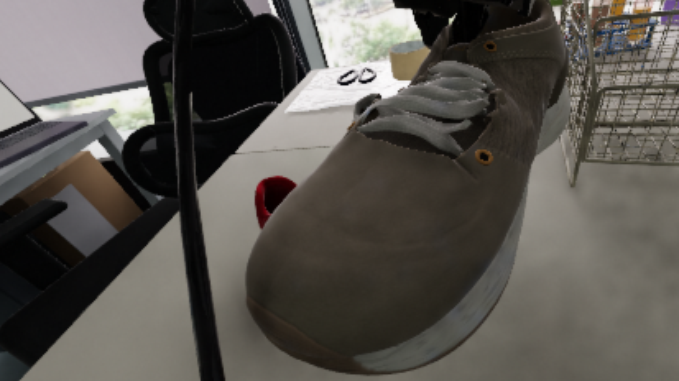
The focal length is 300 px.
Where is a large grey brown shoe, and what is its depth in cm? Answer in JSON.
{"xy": [411, 204], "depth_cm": 9.8}
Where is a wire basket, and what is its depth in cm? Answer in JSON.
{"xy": [591, 123], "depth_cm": 26.2}
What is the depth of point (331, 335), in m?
0.077
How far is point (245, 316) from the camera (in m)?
0.264
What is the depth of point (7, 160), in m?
0.803
